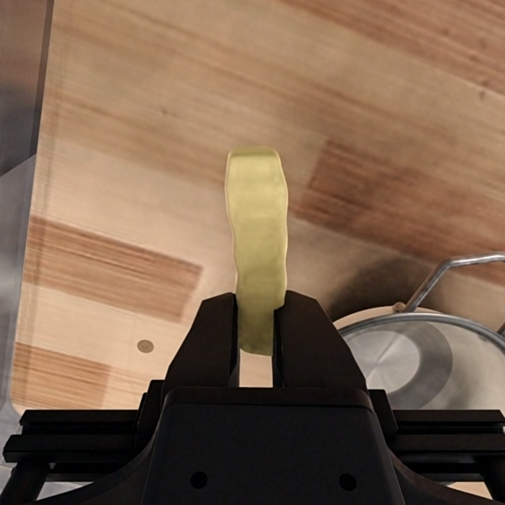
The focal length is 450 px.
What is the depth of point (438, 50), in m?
0.135
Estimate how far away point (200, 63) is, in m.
0.136
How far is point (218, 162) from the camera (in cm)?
15.1
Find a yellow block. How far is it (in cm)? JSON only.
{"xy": [252, 215], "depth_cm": 10.3}
